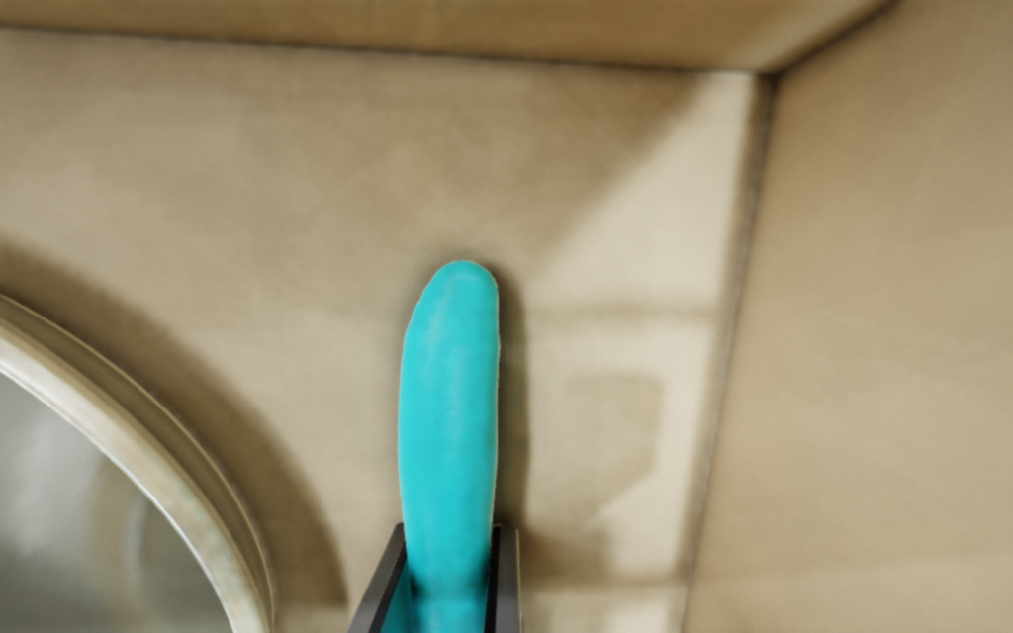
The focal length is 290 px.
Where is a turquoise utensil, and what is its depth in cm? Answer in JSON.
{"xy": [439, 344], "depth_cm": 5.2}
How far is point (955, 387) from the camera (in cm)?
3.7
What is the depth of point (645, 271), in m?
0.07
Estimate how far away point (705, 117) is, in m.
0.06
